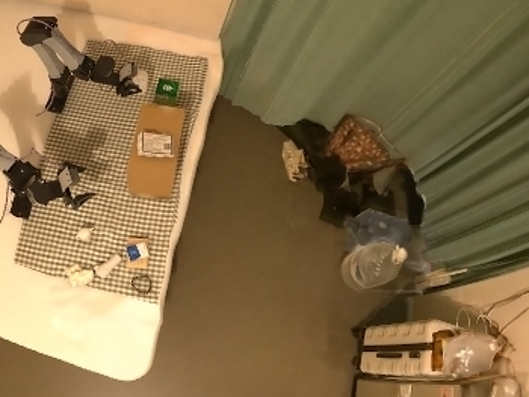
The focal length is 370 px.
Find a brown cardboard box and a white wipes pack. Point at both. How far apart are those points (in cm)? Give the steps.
Brown cardboard box: at (157, 180), depth ≈ 119.0 cm
White wipes pack: at (153, 139), depth ≈ 115.8 cm
Offset in the image plane ≈ 13.6 cm
Depth offset = 119.0 - 115.8 = 3.2 cm
Straight-line distance = sqrt(offset in the image plane^2 + depth offset^2) = sqrt(13.6^2 + 3.2^2) = 14.0 cm
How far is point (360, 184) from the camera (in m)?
2.466
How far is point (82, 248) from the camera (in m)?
1.159
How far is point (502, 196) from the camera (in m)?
1.850
